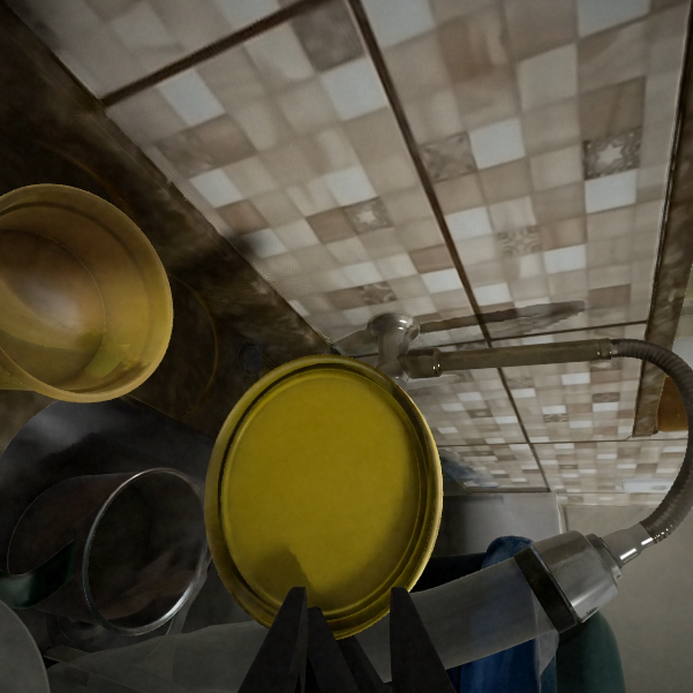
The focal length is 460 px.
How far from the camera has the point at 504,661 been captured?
0.516m

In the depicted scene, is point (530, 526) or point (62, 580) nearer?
point (62, 580)

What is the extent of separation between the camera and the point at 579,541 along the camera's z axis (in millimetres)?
275

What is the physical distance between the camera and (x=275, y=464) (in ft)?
0.716

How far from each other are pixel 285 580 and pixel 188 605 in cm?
37.8

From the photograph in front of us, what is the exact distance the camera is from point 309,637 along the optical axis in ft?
0.574

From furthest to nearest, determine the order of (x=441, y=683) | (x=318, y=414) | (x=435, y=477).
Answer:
(x=318, y=414), (x=435, y=477), (x=441, y=683)

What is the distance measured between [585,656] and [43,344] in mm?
852

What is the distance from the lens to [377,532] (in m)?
0.186

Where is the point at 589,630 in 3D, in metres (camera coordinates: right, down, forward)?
(0.392, 0.457, 0.741)

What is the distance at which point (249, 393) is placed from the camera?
23.2 cm

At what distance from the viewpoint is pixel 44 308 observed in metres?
0.278

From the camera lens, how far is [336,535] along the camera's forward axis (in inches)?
7.62

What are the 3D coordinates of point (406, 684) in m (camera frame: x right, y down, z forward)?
(0.010, 0.056, 0.076)

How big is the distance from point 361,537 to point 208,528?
0.255 ft

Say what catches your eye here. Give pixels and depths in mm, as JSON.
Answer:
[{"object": "flexible gooseneck tap", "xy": [589, 584], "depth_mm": 261}, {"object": "yellow tub lid", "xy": [309, 479], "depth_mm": 207}]

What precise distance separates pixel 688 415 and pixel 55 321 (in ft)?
1.318

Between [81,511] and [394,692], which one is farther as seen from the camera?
[81,511]
